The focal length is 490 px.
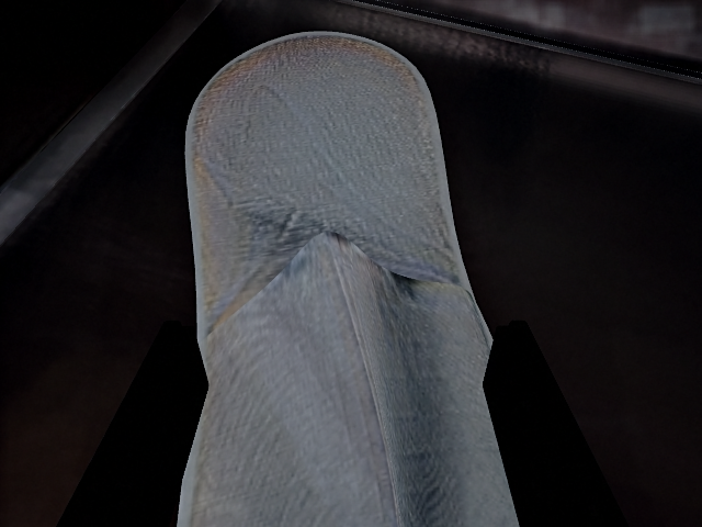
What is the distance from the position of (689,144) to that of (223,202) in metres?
0.227

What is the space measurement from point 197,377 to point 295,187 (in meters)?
0.107

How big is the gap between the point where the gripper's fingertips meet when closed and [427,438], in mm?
35

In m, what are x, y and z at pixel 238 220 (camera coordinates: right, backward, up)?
(-0.046, -0.200, 0.018)

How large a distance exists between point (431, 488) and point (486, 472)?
18 mm

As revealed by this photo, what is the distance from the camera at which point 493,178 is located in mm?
233

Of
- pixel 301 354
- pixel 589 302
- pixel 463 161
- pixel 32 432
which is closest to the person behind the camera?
pixel 301 354

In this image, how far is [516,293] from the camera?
0.661 feet

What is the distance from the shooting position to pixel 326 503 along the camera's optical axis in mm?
126

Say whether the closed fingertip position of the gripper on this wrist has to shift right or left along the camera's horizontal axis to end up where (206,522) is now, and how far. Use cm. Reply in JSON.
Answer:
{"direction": "left", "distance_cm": 4.0}

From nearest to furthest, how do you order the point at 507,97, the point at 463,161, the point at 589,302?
the point at 589,302
the point at 463,161
the point at 507,97

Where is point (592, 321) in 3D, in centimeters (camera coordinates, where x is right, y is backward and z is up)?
(9.6, -19.5, -2.3)

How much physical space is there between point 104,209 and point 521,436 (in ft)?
0.657

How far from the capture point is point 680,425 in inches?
6.87

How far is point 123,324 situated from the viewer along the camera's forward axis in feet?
0.638

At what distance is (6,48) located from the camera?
0.699ft

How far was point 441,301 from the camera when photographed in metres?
0.164

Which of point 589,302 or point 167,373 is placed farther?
point 589,302

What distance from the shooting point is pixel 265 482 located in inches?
5.43

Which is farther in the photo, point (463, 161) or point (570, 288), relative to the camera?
point (463, 161)

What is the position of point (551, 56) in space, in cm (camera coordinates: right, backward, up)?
(11.3, -28.0, 11.7)

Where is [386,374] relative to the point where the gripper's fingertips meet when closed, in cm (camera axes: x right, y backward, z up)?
(1.1, -1.2, -0.8)

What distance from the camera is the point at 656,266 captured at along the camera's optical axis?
0.683ft

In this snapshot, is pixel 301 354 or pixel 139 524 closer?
pixel 139 524

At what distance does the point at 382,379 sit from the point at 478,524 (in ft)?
0.148

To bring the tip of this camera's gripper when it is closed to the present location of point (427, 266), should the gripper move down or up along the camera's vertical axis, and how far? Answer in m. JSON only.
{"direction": "up", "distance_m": 0.022}

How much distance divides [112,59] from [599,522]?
29.9cm
